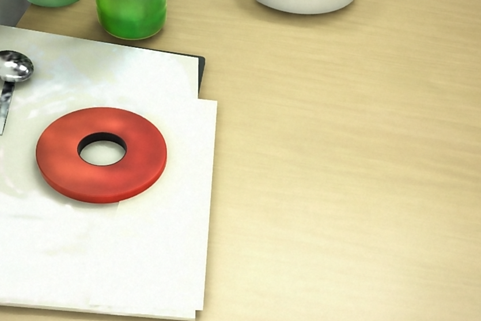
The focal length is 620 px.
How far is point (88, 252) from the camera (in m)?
0.431
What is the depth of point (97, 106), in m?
0.524
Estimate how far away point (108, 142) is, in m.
0.499
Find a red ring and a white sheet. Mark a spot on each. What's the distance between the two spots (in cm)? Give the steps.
Red ring: pixel (115, 123), depth: about 49.9 cm
White sheet: pixel (161, 258), depth: about 43.0 cm
Gap in the image plane: about 11.3 cm
Depth gap = 49.9 - 43.0 = 6.9 cm
Distance = sqrt(gap in the image plane^2 + depth gap^2) = sqrt(11.3^2 + 6.9^2) = 13.2 cm
